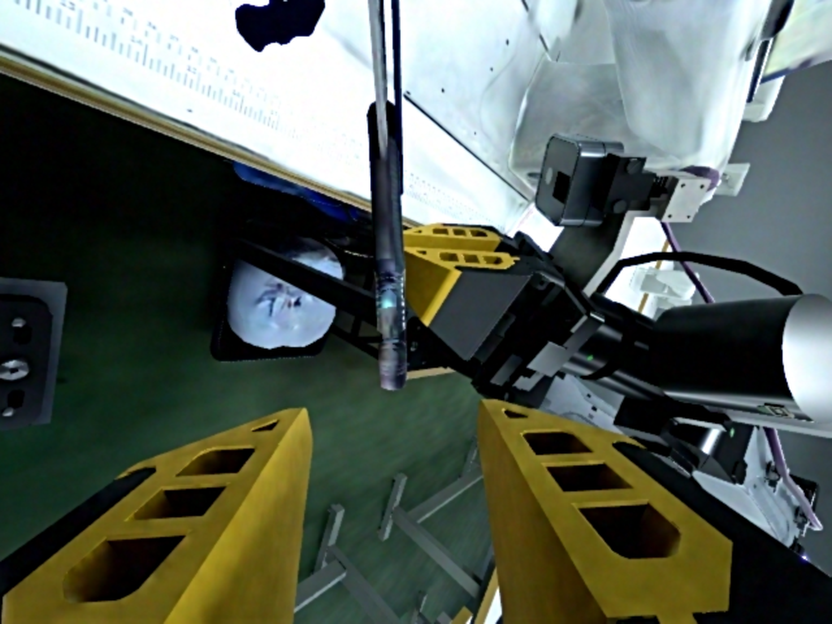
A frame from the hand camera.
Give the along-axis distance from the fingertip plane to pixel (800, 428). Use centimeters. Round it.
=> 4 centimeters
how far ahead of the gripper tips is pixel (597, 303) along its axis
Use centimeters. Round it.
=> 11 centimeters
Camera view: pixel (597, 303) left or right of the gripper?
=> right
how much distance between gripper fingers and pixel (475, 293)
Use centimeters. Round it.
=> 9 centimeters
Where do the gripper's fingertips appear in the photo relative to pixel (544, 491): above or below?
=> above
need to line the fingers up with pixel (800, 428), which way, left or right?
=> right
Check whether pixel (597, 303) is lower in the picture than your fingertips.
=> no
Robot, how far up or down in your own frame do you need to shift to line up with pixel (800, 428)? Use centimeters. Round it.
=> down 6 centimeters
